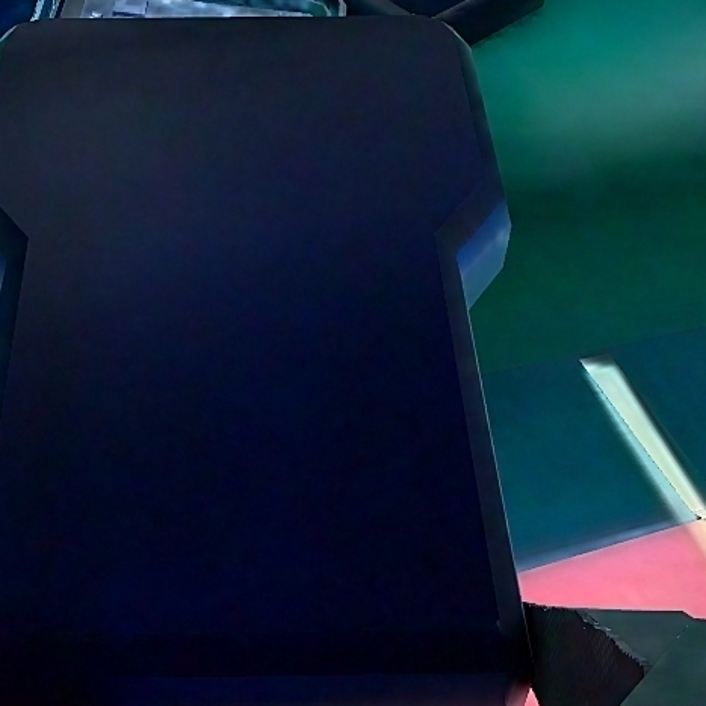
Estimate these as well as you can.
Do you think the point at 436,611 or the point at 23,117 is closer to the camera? point at 436,611
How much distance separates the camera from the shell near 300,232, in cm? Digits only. 21.0
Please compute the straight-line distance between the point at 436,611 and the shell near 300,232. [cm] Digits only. 7.1
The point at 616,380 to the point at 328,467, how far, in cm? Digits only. 19.7
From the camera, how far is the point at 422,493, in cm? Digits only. 18.0
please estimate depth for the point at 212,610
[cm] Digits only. 16.6
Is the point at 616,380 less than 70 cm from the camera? yes
